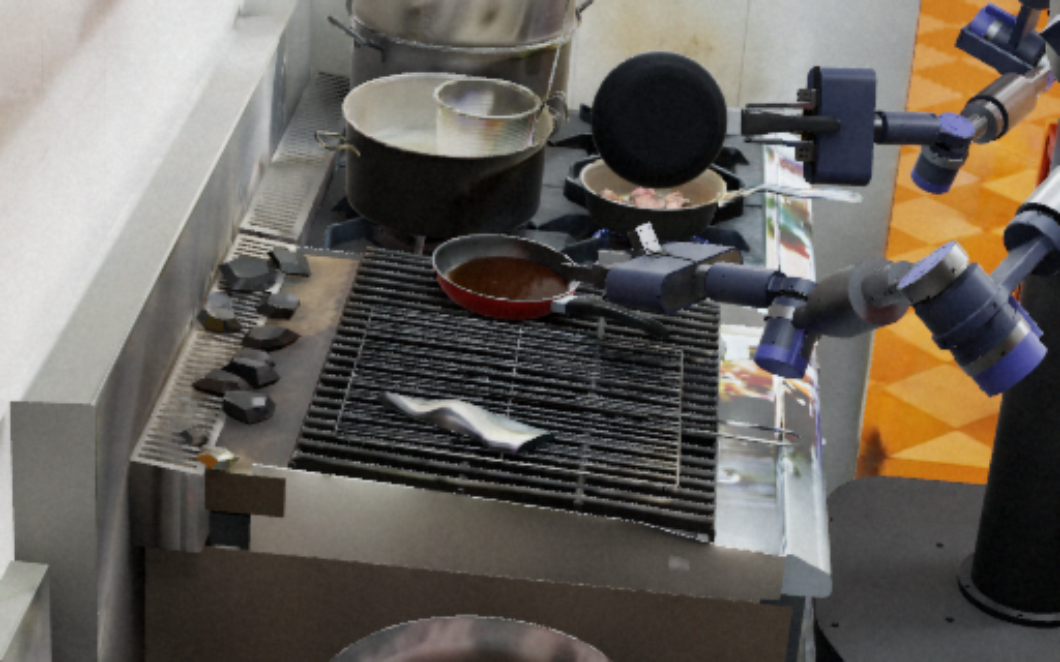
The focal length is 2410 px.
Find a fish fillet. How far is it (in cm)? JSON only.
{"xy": [512, 435], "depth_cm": 264.4}
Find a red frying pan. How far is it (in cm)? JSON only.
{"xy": [520, 272], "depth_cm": 303.8}
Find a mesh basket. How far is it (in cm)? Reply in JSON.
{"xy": [495, 129], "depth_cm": 312.2}
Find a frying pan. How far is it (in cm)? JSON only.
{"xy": [665, 116], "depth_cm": 315.0}
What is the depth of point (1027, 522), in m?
3.215
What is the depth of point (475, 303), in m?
2.926
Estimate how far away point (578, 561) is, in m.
2.598
